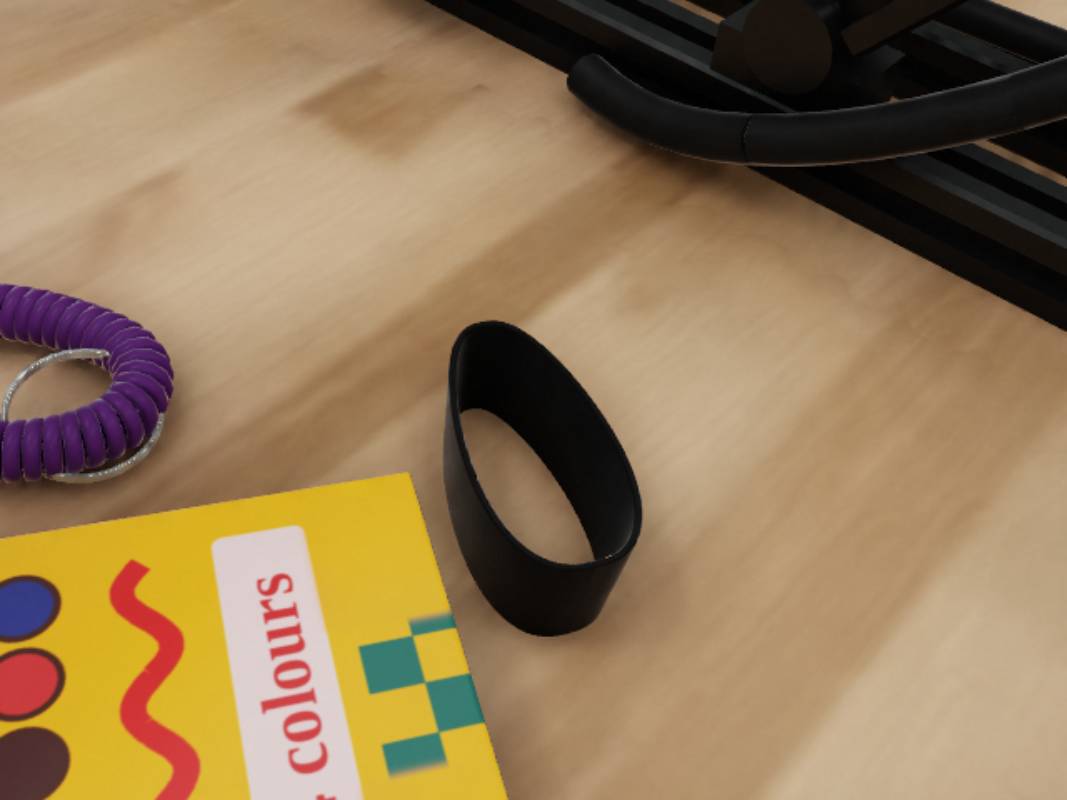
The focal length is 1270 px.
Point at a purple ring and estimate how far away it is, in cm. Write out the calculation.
Location: (84, 425)
Edges: (10, 383), (172, 383)
Apparent size = 172 − 10 = 162 px
Physical size ≈ 2.7 cm
Depth = focal length × physical size / apparent size = 1270 × 2.7 / 162 = 21.2 cm
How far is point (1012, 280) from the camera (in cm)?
26.6
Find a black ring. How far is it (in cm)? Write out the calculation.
Location: (589, 477)
Edges: (446, 503), (621, 445)
Apparent size = √((621 − 446)² + (503 − 445)²) = 184 px
Physical size ≈ 3.1 cm
Depth = focal length × physical size / apparent size = 1270 × 3.1 / 184 = 21.4 cm
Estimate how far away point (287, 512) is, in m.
0.179
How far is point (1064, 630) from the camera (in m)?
0.212
